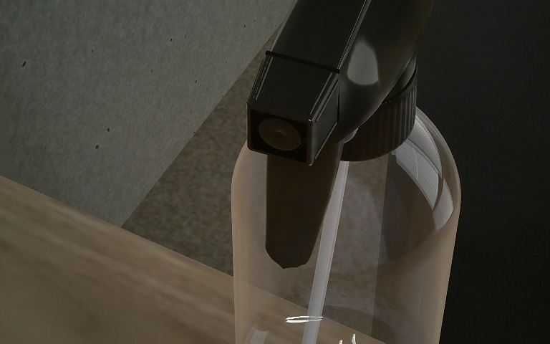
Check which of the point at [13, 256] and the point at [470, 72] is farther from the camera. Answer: Comparing the point at [470, 72] and the point at [13, 256], the more distant object is the point at [470, 72].
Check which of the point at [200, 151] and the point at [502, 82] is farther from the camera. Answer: Comparing the point at [502, 82] and the point at [200, 151], the more distant object is the point at [200, 151].
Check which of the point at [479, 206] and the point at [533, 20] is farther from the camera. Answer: Comparing the point at [533, 20] and the point at [479, 206], the more distant object is the point at [479, 206].
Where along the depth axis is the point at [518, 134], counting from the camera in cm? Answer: The camera is separated from the point at [518, 134] by 65.6 centimetres.
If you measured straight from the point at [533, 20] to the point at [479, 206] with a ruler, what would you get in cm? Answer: In the real scene, the point at [533, 20] and the point at [479, 206] are separated by 12.8 centimetres, point to point.
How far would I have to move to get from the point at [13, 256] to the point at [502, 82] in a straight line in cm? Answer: The 3D distance between the point at [13, 256] and the point at [502, 82] comes to 25.0 centimetres.
